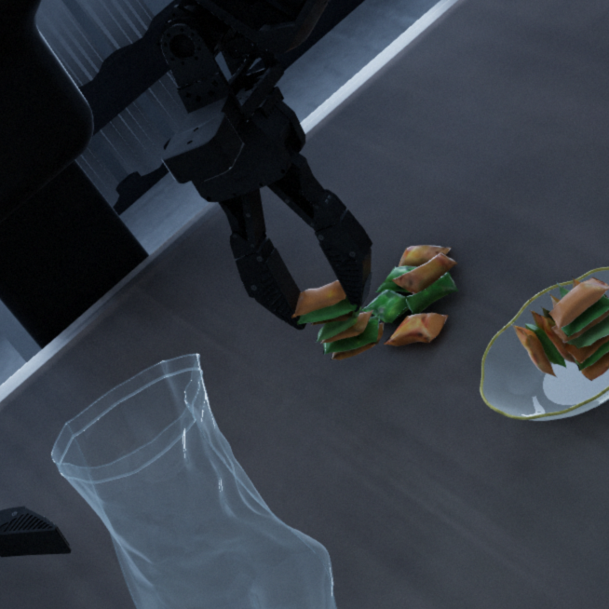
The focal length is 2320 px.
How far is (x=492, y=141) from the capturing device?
206.9cm

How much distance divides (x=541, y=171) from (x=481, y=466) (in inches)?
13.99

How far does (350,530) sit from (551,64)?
55.9cm

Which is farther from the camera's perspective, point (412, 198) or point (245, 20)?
point (412, 198)

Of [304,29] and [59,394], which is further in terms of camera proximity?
[59,394]

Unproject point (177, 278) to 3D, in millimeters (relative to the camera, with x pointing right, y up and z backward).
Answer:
(-121, 24, -2200)

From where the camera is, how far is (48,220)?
91.83 inches

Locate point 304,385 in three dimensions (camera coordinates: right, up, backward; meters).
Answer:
(0.000, -0.068, -1.942)

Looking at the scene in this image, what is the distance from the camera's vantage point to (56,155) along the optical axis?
6.967 feet

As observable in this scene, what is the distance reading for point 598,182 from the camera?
1.926m

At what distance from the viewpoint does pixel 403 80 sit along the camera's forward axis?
2.245 m

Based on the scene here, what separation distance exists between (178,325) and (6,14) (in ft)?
1.068

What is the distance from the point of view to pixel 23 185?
2.117 meters

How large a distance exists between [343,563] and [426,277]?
1.002 ft

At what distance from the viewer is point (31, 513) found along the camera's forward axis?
1.796 meters

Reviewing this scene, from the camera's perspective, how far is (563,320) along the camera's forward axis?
1685mm

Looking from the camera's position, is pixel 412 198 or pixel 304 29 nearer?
pixel 304 29
